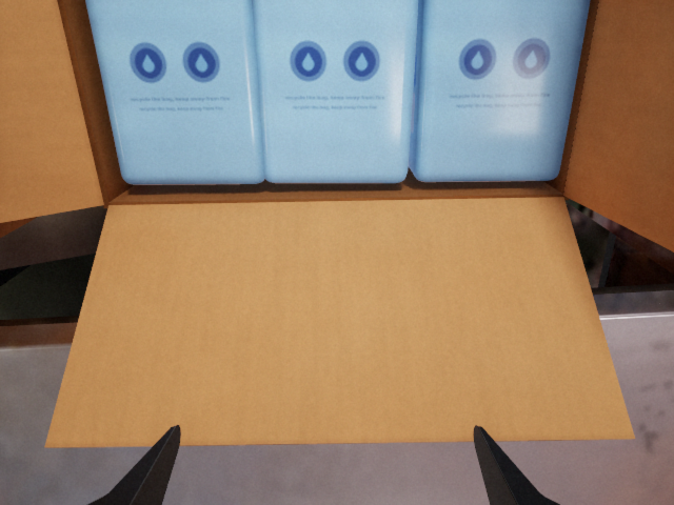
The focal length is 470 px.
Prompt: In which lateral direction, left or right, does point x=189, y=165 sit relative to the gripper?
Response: left

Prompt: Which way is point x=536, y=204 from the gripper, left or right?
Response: right

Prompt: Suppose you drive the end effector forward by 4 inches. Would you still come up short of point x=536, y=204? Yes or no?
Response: Yes

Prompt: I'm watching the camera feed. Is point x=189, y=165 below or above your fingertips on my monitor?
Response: Above

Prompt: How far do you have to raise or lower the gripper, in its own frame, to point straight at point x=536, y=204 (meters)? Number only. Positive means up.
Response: 0.024

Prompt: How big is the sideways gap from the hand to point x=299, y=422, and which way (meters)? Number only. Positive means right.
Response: -0.014

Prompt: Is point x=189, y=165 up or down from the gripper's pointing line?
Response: up

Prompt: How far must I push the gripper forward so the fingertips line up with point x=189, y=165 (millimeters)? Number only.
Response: 145

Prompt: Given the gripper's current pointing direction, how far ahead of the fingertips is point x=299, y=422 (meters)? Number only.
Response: 0.045

